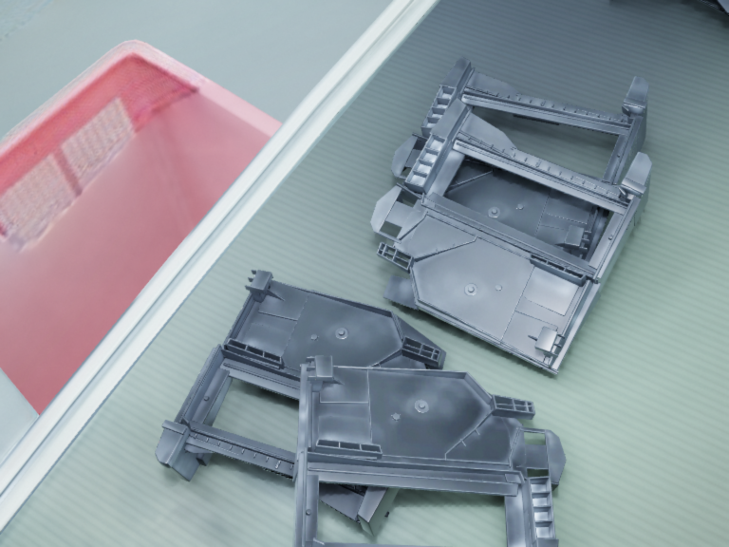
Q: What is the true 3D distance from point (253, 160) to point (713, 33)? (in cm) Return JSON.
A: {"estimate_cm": 42.6}
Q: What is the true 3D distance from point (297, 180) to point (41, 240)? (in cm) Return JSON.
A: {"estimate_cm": 79.2}
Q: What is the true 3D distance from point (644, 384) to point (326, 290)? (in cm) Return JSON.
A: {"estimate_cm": 26.3}
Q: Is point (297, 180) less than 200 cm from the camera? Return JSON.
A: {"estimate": true}
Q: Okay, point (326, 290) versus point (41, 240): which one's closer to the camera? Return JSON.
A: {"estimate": "point (326, 290)"}
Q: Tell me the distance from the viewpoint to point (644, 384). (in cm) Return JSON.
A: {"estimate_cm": 81.9}
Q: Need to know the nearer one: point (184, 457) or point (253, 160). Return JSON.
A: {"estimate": "point (184, 457)"}
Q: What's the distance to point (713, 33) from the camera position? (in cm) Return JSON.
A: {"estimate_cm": 100.6}
